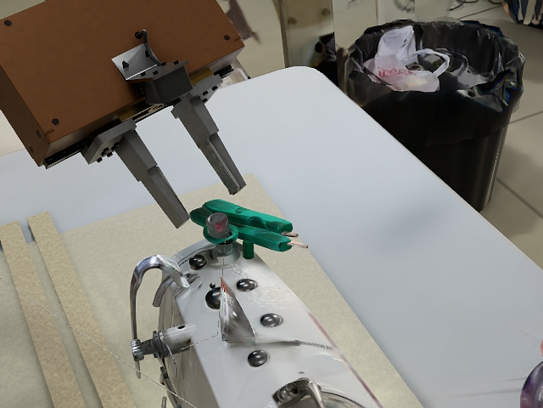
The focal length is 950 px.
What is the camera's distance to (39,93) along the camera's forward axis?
57.7 centimetres

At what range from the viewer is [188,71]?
0.62 meters

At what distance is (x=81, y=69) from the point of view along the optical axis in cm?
59.3

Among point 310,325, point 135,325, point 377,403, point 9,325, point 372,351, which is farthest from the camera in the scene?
point 9,325

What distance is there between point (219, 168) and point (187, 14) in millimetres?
105

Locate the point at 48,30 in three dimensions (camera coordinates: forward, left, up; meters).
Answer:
(0.592, 0.138, 0.108)

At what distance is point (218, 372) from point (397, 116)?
1.47 metres

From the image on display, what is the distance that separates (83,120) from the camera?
583 millimetres

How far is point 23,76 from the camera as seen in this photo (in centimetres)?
57.6

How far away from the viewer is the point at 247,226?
59.2 cm

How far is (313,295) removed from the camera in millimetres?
872

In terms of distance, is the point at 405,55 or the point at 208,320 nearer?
the point at 208,320

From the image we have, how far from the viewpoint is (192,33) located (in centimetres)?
63.2

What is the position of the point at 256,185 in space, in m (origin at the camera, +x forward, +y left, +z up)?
(1.029, 0.016, 0.020)

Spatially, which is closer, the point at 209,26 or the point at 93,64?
the point at 93,64

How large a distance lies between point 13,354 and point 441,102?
123.0 cm

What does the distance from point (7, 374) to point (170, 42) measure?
36.9cm
